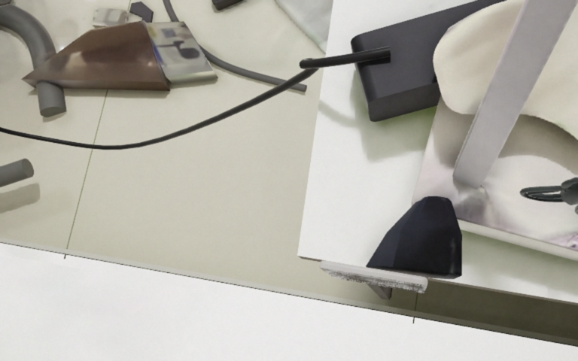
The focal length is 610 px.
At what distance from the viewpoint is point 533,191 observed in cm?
26.8

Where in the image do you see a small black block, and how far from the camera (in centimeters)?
(424, 228), 31.5 centimeters

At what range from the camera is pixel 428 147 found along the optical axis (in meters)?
0.354

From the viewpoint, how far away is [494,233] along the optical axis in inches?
13.72

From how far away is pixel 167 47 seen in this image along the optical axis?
1.260 meters

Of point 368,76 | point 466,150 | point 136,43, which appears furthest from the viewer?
point 136,43

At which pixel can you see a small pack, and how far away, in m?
[169, 53], 1.256 m

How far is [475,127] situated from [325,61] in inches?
4.21

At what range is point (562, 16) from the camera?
0.238 meters

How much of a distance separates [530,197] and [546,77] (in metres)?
0.081

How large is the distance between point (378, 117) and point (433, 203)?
9.7cm

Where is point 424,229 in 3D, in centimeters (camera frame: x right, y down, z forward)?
(7.0, 2.5, 31.5)

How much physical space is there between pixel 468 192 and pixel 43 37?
1.218 meters

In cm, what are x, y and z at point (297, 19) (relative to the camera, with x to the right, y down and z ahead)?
(1.8, -33.0, 124.5)

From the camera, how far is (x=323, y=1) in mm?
1223

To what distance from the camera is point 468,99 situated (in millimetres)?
322

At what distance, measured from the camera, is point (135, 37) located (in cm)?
126.7

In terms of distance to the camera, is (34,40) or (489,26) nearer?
(489,26)

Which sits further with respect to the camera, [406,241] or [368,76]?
[368,76]
